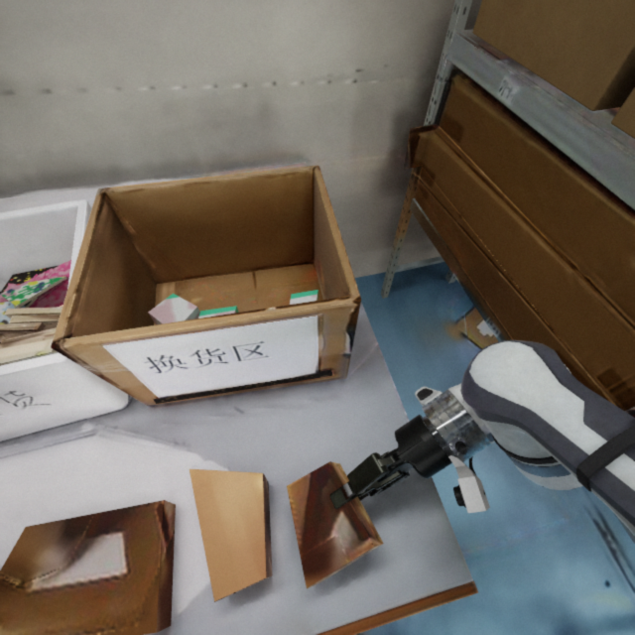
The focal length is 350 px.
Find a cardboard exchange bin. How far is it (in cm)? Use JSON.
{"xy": [205, 232], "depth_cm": 75.3}
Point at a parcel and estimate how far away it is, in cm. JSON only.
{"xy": [318, 534], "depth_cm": 48.4}
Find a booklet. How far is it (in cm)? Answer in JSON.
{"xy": [40, 313], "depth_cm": 59.3}
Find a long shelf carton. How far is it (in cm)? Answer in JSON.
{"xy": [579, 320], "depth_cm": 72.4}
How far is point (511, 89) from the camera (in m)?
0.753
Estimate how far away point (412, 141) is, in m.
1.086
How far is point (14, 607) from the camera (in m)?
0.465
